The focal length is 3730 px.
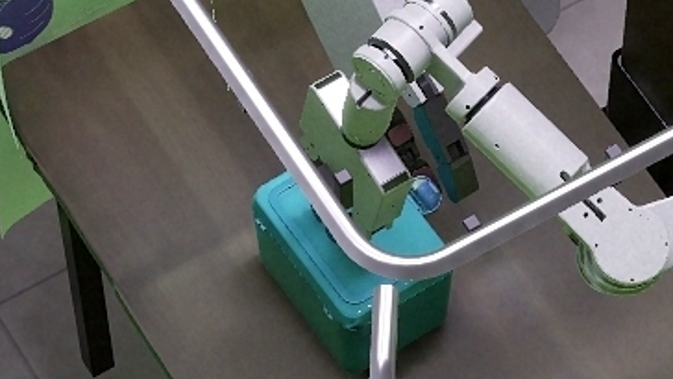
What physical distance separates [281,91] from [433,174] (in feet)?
0.932

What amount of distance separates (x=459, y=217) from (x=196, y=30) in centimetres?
124.9

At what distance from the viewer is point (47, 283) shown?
211.25 inches

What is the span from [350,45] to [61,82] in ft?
1.469

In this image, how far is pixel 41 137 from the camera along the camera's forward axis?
4.626 metres

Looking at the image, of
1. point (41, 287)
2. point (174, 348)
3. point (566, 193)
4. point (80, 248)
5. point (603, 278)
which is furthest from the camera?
point (41, 287)

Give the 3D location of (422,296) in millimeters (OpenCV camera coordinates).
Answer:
(101, 126, 4376)

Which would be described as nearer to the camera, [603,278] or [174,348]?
[603,278]

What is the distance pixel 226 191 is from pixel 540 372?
1.494 feet

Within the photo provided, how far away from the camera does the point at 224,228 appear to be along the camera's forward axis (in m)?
4.558

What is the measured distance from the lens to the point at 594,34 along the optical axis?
18.252 feet

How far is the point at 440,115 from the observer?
4.357 meters

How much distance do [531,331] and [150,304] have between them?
461mm

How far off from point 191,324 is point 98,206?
0.202 metres

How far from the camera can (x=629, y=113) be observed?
465.3cm

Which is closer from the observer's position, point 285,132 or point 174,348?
point 285,132

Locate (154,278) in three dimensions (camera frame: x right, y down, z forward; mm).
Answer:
(-221, 108, 4525)

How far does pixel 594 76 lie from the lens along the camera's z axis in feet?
18.131

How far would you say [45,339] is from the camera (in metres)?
5.321

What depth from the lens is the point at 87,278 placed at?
5.045m

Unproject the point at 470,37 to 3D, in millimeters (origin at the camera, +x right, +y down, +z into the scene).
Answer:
(143, -162, 3992)

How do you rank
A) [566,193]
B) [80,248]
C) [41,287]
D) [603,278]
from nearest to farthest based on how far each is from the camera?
[566,193] < [603,278] < [80,248] < [41,287]
